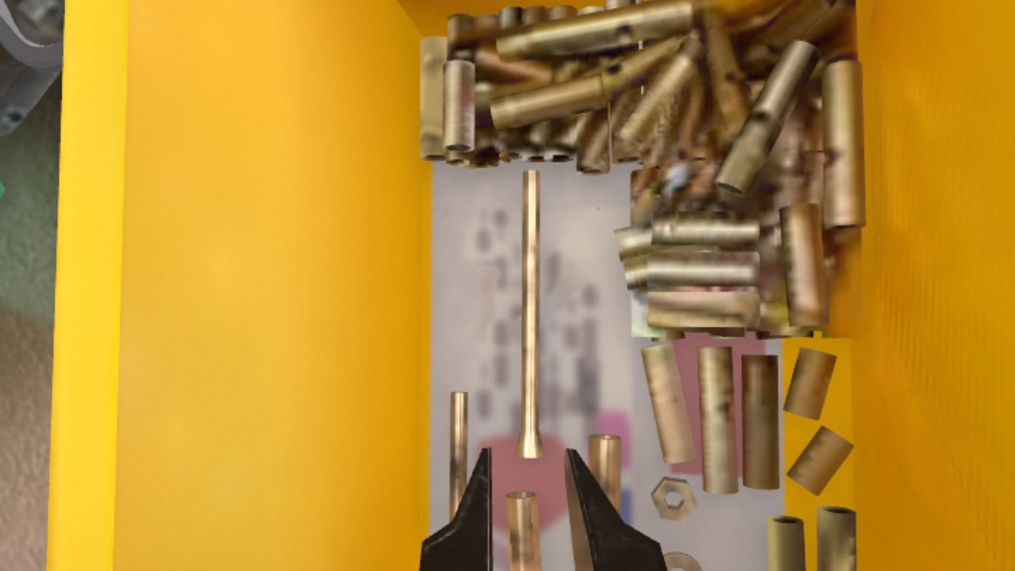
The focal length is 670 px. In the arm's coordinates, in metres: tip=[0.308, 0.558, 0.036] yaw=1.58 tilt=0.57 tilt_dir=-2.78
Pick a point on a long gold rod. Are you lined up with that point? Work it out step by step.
Long gold rod: pixel (530, 409)
Where the gripper would land: (547, 431)
Offset right in the image ~ -0.004 m
Offset up in the image ~ 0.007 m
Image right, in the arm's axes = (cos(yaw), sin(yaw)) = (cos(1.58), sin(1.58)) = (-0.009, 1.000)
Image up, in the arm's axes = (-sin(yaw), cos(yaw)) = (-1.000, -0.009)
Move = offset right * image right + offset up * image up = -0.004 * (-0.009, 1.000) + 0.007 * (-1.000, -0.009) = (-0.007, -0.004) m
Target = tip + move = (0.308, 0.558) + (-0.007, -0.004) = (0.301, 0.554) m
Length of the move = sqrt((-0.007)**2 + (-0.004)**2) = 0.008 m
Lined up (within 0.02 m)? 0.008 < 0.02, so yes
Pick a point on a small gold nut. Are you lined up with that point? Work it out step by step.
Small gold nut: pixel (684, 491)
Where the gripper would land: (547, 431)
Offset right in the image ~ 0.035 m
Offset up in the image ~ -0.013 m
Image right, in the arm's axes = (cos(yaw), sin(yaw)) = (cos(1.58), sin(1.58)) = (-0.009, 1.000)
Image up, in the arm's axes = (-sin(yaw), cos(yaw)) = (-1.000, -0.009)
Move = offset right * image right + offset up * image up = 0.035 * (-0.009, 1.000) + (-0.013) * (-1.000, -0.009) = (0.013, 0.035) m
Target = tip + move = (0.308, 0.558) + (0.013, 0.035) = (0.321, 0.593) m
Length of the move = sqrt(0.013**2 + 0.035**2) = 0.037 m
Lined up (within 0.02 m)? 0.037 >= 0.02, so no
